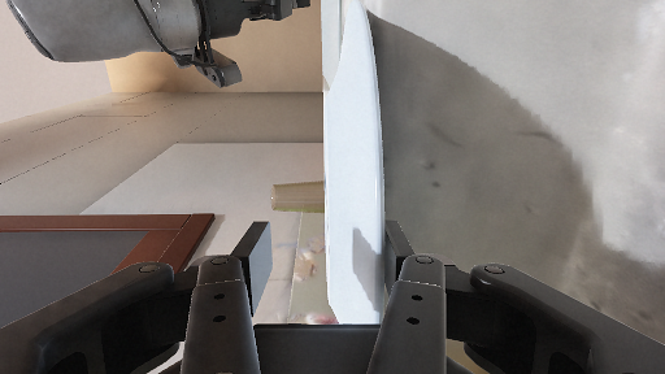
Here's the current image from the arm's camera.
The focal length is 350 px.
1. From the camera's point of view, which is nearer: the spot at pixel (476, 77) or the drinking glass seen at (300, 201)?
Should be the spot at pixel (476, 77).
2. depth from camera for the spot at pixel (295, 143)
Looks like 125.0 cm.
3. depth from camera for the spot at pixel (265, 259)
13.7 cm.
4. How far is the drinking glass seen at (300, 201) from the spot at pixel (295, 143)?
About 62.8 cm apart.
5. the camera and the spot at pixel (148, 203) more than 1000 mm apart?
no
